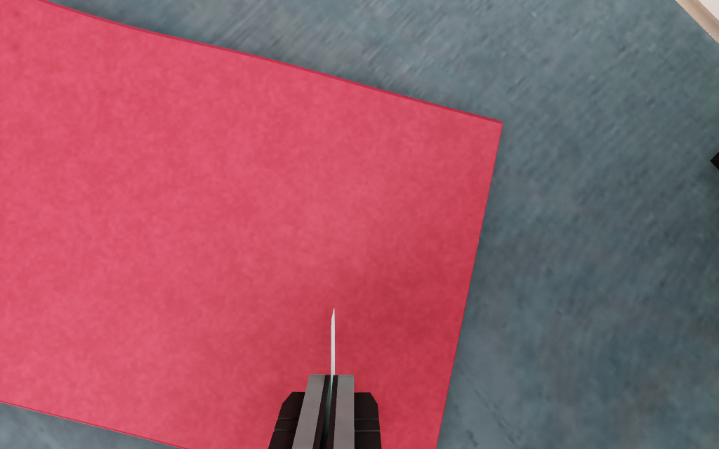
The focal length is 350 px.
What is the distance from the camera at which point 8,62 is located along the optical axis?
145 millimetres

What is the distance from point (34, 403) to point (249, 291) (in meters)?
0.098

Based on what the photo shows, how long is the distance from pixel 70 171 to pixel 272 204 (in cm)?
8.4

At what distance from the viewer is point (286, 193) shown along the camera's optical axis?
145 mm

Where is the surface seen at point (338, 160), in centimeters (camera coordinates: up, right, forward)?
(2.7, -0.9, 14.6)

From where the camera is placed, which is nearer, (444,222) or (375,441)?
(375,441)

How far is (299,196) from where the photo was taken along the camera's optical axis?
5.73 inches

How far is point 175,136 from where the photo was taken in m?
0.145

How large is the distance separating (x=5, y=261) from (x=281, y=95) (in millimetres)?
132

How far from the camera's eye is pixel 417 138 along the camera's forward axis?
0.479 ft

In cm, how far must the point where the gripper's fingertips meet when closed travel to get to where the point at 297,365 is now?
3.9

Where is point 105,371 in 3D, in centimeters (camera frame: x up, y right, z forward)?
(-6.0, -10.4, 14.4)

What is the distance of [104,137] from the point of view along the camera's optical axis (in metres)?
0.145

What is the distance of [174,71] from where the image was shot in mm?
146

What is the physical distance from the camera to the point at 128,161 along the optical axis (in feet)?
0.476

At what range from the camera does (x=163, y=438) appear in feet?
0.473

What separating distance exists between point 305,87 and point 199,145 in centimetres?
5.0

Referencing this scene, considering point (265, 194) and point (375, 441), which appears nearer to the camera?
point (375, 441)

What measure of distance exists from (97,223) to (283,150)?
82 millimetres

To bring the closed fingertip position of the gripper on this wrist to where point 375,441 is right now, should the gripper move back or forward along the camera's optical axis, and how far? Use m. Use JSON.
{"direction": "back", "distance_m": 0.018}

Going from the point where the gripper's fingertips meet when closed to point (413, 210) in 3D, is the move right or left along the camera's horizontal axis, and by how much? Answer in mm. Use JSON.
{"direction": "right", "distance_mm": 31}

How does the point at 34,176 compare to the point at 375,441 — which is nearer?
the point at 375,441

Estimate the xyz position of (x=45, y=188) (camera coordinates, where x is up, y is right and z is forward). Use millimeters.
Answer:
(15, -129, 145)

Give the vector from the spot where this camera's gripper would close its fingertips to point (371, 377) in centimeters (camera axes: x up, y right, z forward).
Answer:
(-0.4, 1.4, 3.5)

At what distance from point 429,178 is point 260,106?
0.076 meters
